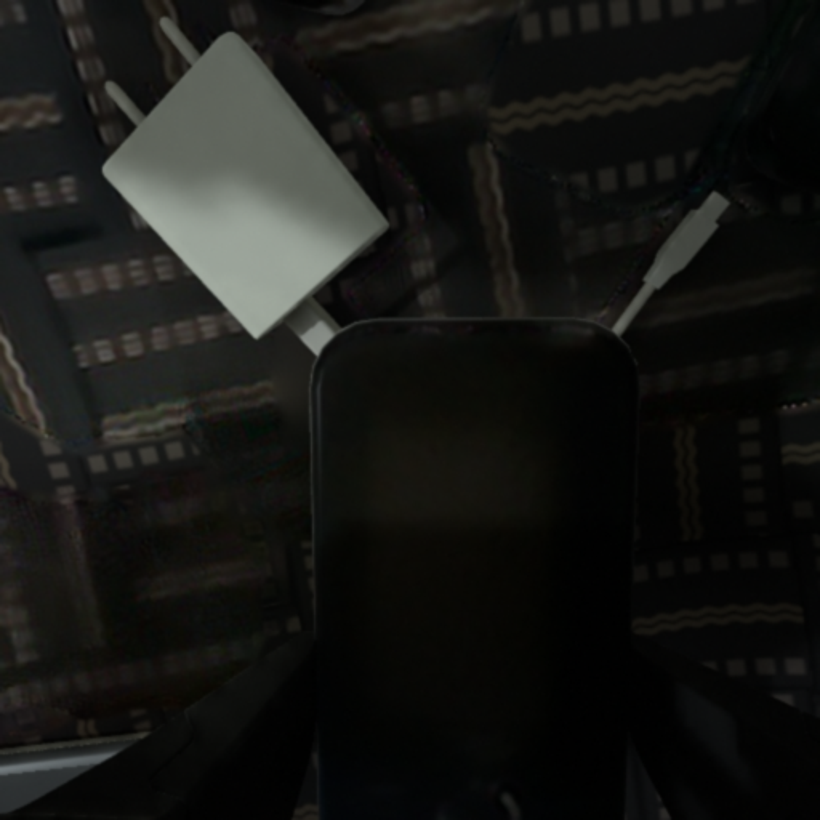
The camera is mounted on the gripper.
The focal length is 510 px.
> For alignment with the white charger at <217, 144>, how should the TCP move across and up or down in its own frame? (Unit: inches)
You'd move 2.2 inches to the left and 4.4 inches up.
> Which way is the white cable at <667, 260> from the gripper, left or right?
Easy: right.
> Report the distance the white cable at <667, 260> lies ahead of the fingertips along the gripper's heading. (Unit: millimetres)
About 44 millimetres.
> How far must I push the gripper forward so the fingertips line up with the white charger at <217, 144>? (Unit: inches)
1.1 inches or so.
